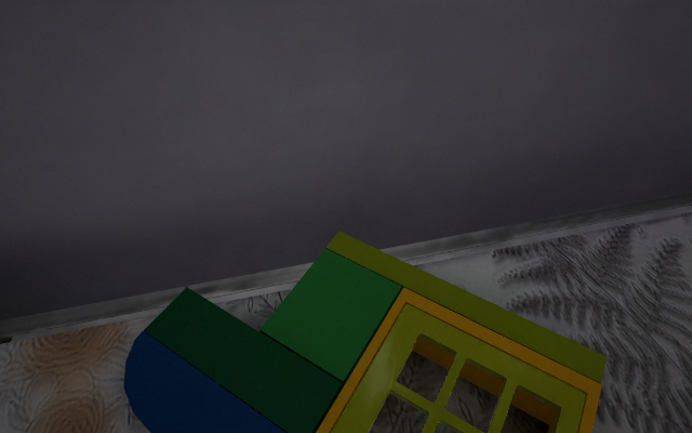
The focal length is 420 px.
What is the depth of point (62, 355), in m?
0.16
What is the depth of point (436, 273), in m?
0.19
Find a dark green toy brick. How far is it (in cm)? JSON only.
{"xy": [247, 369], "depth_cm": 12.7}
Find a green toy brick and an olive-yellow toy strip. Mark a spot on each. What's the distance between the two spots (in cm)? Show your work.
Green toy brick: pixel (332, 307), depth ≈ 14.0 cm
Olive-yellow toy strip: pixel (587, 365), depth ≈ 12.5 cm
Difference across the image ≈ 7.8 cm
Depth difference = 14.0 − 12.5 = 1.5 cm
Total distance = √(difference across the image² + depth difference²) = √(7.8² + 1.5²) = 7.9 cm
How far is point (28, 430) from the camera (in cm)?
14.6
